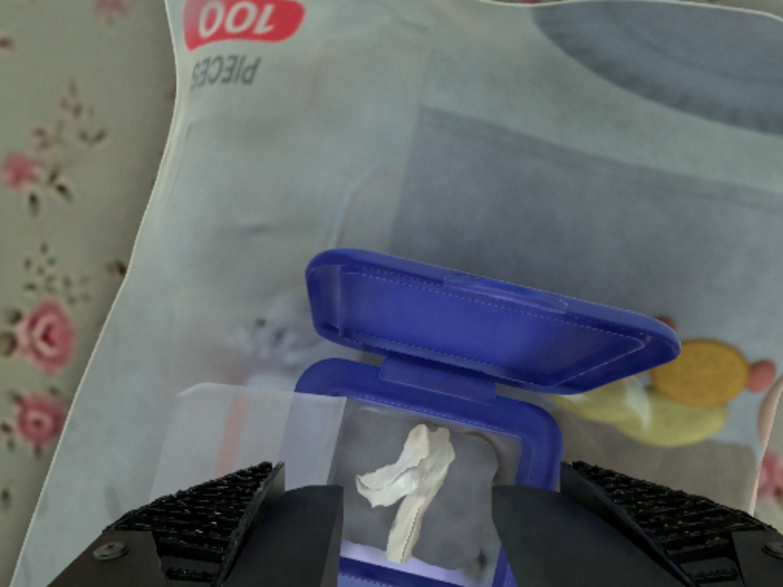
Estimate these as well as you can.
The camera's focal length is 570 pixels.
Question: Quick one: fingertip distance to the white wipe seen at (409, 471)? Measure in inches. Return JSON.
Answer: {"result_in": 0.4}

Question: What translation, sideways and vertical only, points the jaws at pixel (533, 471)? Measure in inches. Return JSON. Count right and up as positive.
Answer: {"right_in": 1.2, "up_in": 0.2}

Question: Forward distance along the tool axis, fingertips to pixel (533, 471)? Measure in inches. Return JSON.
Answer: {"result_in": 0.2}

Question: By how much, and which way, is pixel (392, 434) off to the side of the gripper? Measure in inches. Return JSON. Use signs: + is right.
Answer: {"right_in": -0.2}

